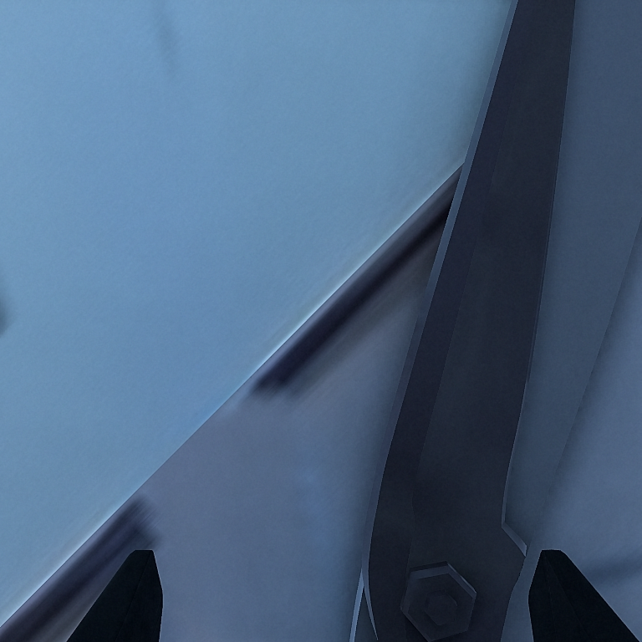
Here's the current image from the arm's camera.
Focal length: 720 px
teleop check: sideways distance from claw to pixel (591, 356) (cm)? right: 4.7
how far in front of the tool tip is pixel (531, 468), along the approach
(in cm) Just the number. 2.5
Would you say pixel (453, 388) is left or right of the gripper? right
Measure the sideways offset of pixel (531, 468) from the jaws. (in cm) right: 3.6
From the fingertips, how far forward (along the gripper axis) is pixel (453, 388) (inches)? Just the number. 1.0
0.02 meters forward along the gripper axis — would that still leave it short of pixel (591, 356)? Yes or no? Yes.
